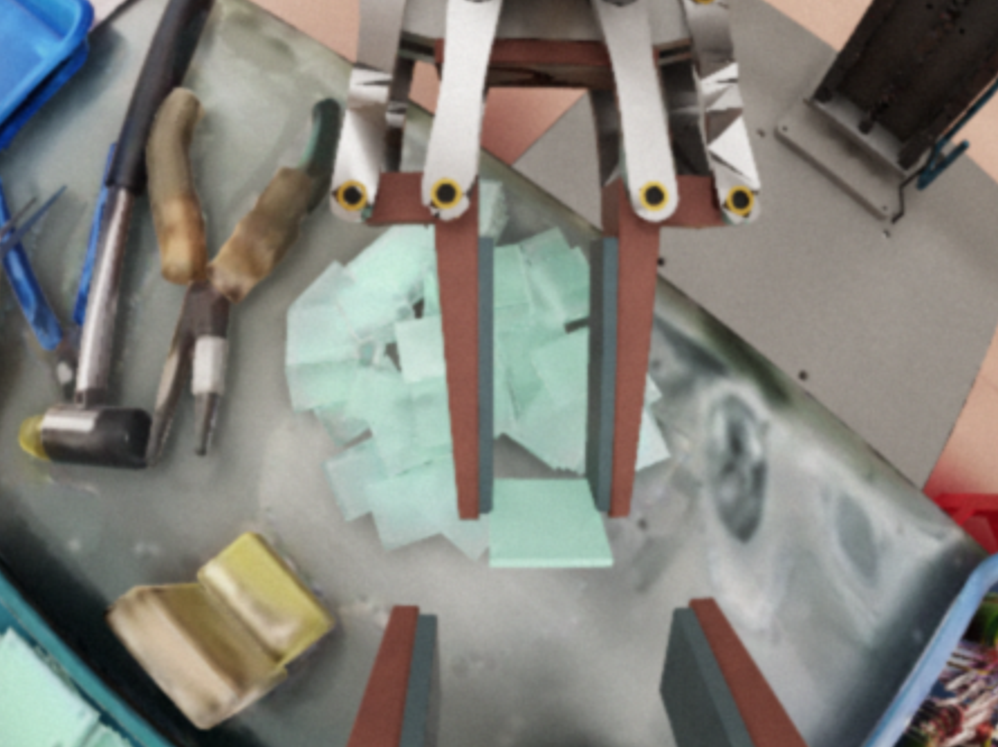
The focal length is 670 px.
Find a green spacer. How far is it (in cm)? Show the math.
Position in the image: (530, 526)
Endpoints: (488, 523), (603, 523)
Size in the image = 603 - 488 = 115 px
True size ≈ 2.4 cm
Depth = focal length * true size / size in the image = 670 * 2.4 / 115 = 14.0 cm
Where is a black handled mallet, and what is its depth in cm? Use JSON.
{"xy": [178, 32], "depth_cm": 28.1}
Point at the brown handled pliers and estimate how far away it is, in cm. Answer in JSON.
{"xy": [288, 187], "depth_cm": 25.1}
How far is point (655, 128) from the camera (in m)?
0.125
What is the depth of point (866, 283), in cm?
65.0
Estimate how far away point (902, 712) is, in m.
0.185
